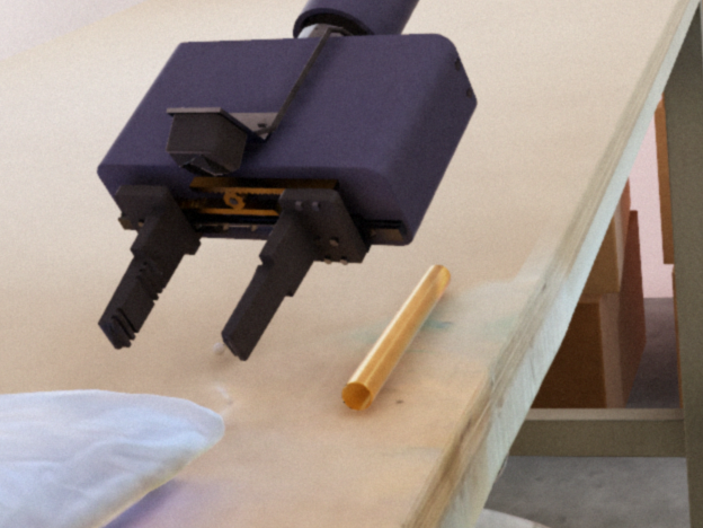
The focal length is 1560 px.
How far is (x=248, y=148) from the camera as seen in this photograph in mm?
661

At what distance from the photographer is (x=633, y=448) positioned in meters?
2.095

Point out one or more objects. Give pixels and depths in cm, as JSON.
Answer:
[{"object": "copper-orange tube", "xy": [353, 395], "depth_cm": 64.5}]

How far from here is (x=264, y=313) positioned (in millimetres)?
624

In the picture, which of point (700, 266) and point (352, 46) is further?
point (700, 266)

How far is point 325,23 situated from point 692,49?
1261 millimetres

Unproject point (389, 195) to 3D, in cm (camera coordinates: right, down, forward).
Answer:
(1.5, -2.8, 63.1)

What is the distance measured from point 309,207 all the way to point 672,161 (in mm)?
1389

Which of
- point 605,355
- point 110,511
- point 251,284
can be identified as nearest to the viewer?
point 110,511

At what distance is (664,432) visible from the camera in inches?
81.73

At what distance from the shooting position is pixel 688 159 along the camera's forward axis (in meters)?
1.946

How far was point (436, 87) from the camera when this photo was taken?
0.658 metres

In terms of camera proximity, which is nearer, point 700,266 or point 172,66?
point 172,66

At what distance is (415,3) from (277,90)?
0.105 meters

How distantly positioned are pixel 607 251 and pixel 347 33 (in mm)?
1737

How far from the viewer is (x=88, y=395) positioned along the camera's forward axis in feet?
1.906

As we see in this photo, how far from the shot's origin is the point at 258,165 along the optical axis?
2.134 ft

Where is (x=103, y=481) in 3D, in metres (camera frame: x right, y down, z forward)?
(-0.080, 0.070, 0.504)
